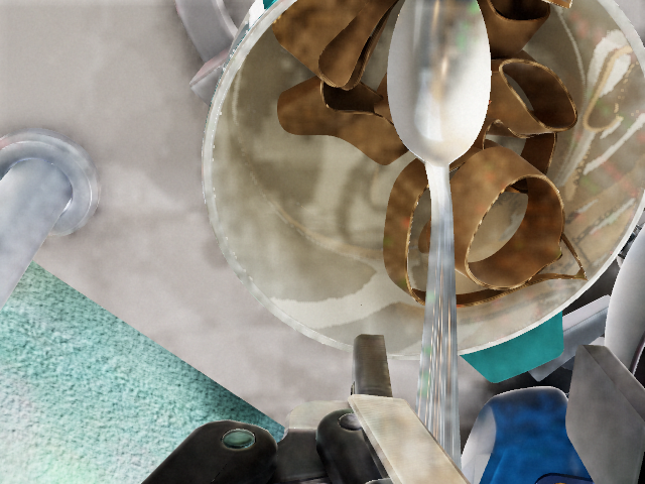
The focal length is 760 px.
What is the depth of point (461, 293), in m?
0.26
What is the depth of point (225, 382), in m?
0.35
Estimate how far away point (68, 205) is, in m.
0.29
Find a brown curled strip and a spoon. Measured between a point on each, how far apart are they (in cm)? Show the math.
Brown curled strip: at (502, 269), depth ≈ 24.2 cm
Spoon: at (419, 58), depth ≈ 21.8 cm
Difference across the image ≈ 6.8 cm
Depth difference = 24.2 - 21.8 = 2.4 cm
Distance = √(difference across the image² + depth difference²) = √(6.8² + 2.4²) = 7.2 cm
